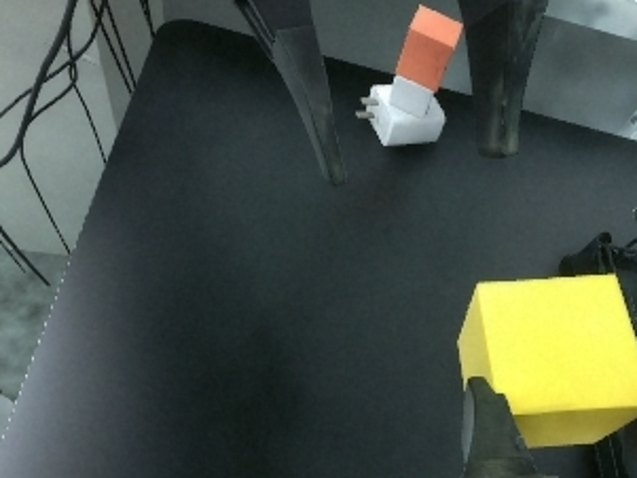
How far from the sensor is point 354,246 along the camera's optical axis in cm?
36.1

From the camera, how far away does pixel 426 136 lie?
43.7 cm

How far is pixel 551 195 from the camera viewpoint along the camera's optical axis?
0.439 m

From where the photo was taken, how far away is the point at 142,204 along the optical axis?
351 millimetres

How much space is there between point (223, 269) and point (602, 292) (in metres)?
0.254

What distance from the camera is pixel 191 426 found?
0.261 meters

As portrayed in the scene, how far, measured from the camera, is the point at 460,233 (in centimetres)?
38.9

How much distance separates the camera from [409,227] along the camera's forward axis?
1.256 feet

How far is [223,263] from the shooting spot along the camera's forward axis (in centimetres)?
33.2

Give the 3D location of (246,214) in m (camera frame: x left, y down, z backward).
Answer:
(0.047, -0.012, -0.362)

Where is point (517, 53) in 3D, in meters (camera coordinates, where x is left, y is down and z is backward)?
(-0.069, -0.060, -0.175)

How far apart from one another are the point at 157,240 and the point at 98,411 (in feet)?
0.384

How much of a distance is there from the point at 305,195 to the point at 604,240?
0.232 meters

